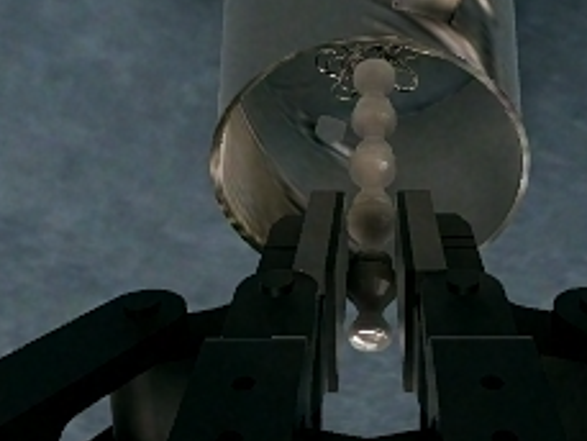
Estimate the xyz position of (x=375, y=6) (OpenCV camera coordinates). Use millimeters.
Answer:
(15, -40, 145)

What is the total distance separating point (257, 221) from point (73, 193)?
0.11m

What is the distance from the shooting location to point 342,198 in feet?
0.49

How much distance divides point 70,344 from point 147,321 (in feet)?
0.03

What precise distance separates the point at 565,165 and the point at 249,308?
0.16 meters

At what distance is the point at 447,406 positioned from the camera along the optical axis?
0.272ft

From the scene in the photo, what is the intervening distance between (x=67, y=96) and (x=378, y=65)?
0.325 feet

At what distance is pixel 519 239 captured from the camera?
0.27 metres

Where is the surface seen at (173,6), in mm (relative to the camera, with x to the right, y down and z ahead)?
(-33, -59, 219)

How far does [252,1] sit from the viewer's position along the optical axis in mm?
167

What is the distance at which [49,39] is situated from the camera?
0.23 metres

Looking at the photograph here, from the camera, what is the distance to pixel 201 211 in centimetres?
27.0

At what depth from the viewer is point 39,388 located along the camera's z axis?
99mm

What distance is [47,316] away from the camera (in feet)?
1.02

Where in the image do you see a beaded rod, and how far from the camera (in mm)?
[372,273], 155 mm
